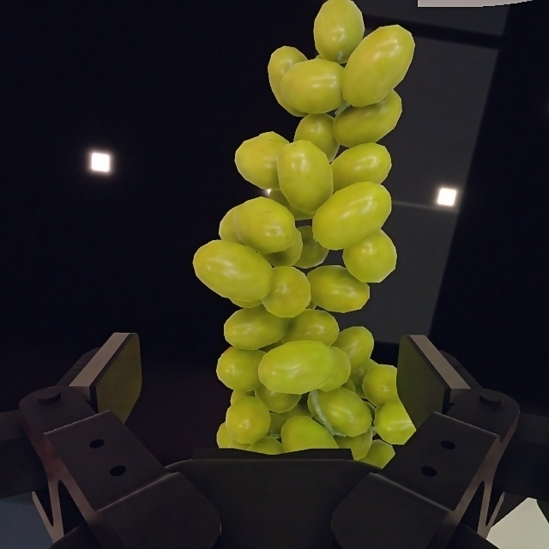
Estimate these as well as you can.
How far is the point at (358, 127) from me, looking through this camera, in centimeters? Roughly 17.9 centimeters.
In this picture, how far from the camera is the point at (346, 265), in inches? Roughly 6.8 inches.
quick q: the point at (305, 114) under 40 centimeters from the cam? Yes.
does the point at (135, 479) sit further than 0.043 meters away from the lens Yes.
